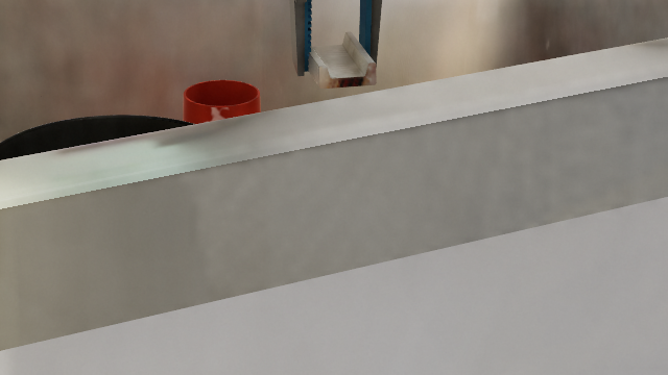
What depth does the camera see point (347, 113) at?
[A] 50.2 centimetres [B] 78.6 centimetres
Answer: [B]
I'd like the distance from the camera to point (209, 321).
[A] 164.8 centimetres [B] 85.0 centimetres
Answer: [B]
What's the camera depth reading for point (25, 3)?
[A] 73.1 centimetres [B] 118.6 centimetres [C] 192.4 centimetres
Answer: [B]
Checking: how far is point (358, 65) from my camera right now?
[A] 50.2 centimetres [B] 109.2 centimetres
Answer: [B]
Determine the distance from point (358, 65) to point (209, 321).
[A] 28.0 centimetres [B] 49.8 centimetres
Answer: [A]
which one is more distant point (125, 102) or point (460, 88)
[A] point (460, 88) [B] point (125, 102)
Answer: [B]
